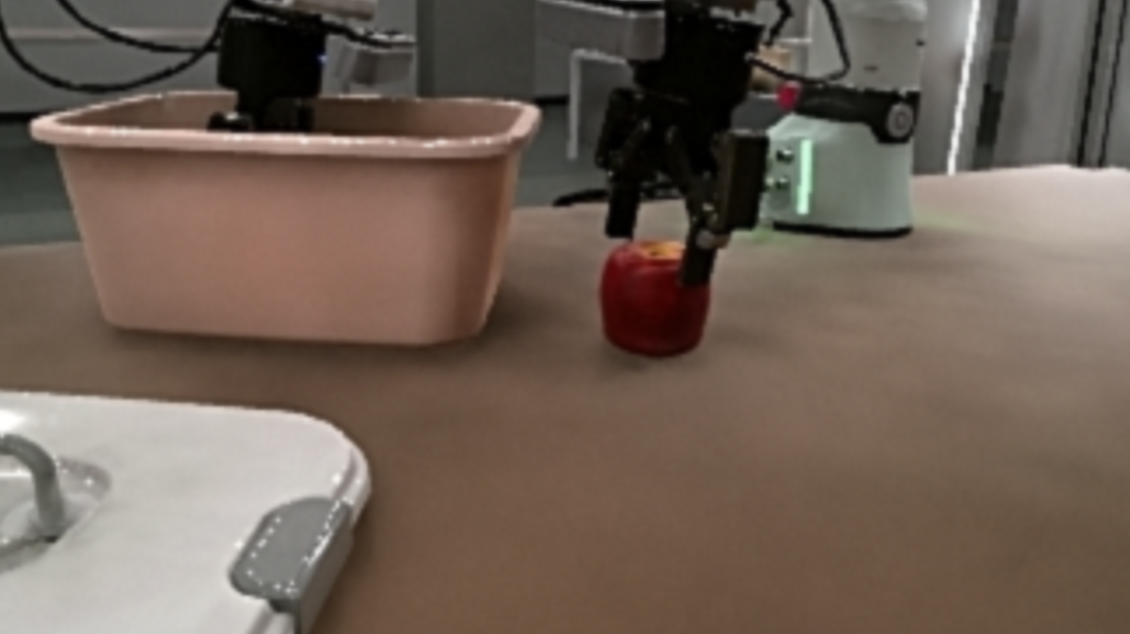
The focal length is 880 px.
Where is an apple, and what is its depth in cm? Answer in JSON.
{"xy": [680, 320], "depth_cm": 56.8}
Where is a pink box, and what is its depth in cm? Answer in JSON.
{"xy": [376, 260], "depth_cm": 56.2}
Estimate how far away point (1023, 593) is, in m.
0.358
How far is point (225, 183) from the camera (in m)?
0.552
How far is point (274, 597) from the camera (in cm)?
31.3
